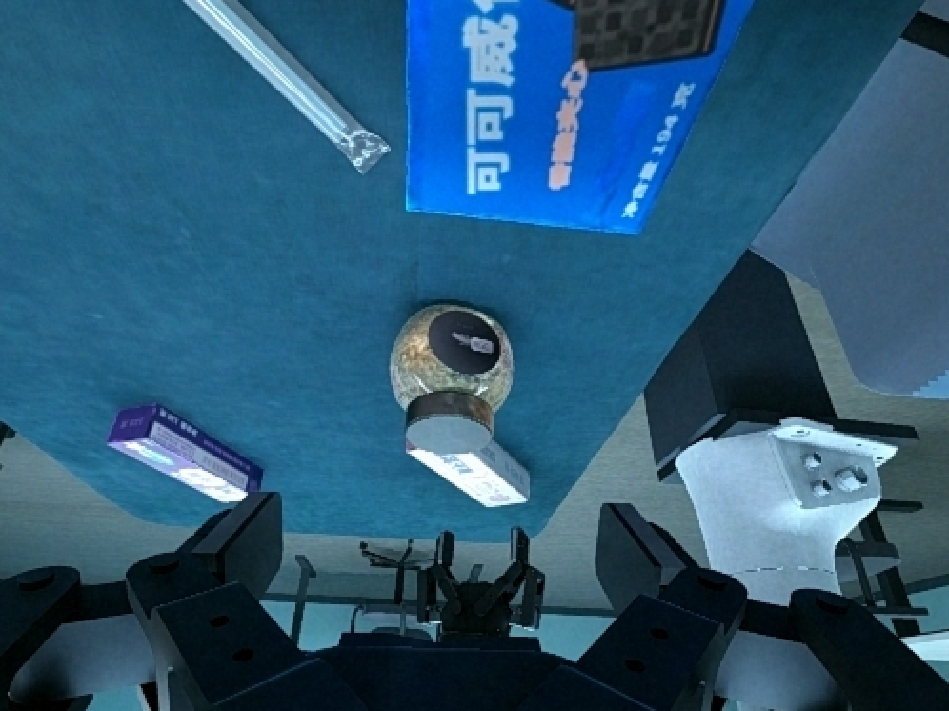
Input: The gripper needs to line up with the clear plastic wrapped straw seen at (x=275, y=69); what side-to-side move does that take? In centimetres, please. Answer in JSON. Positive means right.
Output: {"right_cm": -8.0}
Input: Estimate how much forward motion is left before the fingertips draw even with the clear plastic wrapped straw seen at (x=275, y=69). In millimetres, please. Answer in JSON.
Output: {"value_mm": 147}
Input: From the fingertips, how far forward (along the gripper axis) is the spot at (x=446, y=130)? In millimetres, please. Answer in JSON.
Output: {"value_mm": 57}
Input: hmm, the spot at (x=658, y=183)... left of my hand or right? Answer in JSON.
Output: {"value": "right"}
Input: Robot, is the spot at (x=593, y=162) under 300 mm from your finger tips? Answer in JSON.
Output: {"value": true}
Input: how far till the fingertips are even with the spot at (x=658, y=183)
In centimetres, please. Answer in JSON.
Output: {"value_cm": 6.8}
